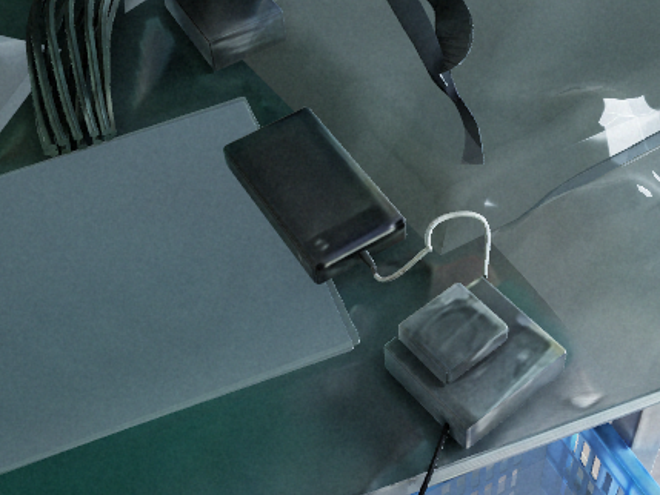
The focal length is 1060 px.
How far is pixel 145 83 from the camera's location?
3.158ft

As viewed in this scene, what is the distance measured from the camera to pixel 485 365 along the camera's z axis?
72.4cm

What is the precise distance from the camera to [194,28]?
37.64 inches

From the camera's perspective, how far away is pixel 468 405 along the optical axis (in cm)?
70.7

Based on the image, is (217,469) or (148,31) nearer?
(217,469)

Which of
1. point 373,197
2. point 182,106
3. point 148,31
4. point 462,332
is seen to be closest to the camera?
point 462,332

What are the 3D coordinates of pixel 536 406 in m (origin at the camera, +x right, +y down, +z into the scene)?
(0.141, 0.109, 0.737)

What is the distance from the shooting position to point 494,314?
72.7 cm

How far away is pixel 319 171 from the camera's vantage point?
847 millimetres

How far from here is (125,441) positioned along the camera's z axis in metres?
0.744

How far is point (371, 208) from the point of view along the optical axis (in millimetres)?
820

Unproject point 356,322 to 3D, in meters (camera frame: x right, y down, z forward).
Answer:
(0.019, 0.055, 0.790)

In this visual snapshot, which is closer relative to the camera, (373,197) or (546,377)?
(546,377)

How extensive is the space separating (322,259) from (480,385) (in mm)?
157

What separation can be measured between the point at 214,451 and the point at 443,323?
18.0cm

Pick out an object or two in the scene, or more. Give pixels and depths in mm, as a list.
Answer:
- black strap (434, 57): 821 mm
- blue plastic crate (620, 465): 1075 mm

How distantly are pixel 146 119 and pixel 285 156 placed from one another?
152 mm

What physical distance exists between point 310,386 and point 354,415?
0.040m
